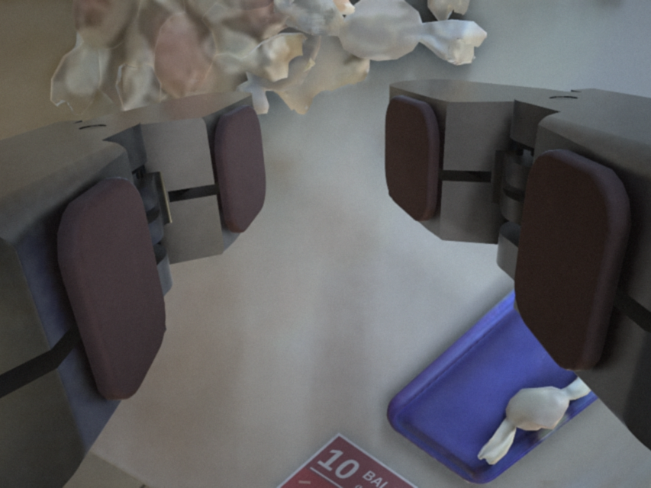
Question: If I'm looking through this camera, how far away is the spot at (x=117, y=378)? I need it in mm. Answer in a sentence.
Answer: The distance from the camera to the spot at (x=117, y=378) is 64 millimeters.

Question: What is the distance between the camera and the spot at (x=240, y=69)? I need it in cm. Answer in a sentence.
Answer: The spot at (x=240, y=69) sits 18.0 centimeters from the camera.

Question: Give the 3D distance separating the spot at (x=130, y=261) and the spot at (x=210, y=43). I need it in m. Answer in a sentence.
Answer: Measured point to point, the spot at (x=130, y=261) and the spot at (x=210, y=43) are 0.131 meters apart.

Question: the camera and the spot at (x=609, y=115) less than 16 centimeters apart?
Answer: yes

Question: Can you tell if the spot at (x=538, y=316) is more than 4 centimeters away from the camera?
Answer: yes

